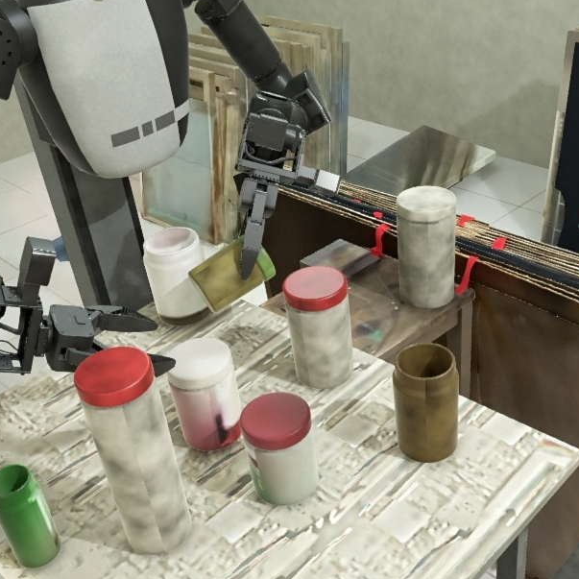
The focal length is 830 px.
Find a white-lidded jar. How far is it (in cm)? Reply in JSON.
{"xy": [215, 399], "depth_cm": 114.7}
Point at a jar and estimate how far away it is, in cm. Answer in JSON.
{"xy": [227, 279], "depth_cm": 131.2}
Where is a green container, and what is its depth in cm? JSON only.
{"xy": [31, 544], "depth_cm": 103.0}
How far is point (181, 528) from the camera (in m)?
1.054
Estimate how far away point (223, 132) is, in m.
3.158
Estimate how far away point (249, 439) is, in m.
1.045
